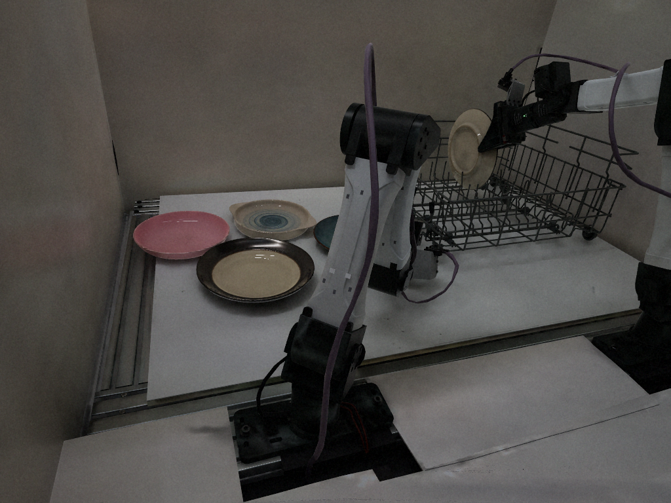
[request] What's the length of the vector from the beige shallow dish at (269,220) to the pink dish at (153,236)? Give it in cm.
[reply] 26.8
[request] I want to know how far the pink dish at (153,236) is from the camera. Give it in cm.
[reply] 94.4
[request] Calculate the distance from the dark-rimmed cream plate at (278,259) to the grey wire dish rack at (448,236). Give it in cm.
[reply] 38.4
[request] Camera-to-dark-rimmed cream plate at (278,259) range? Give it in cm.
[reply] 89.4
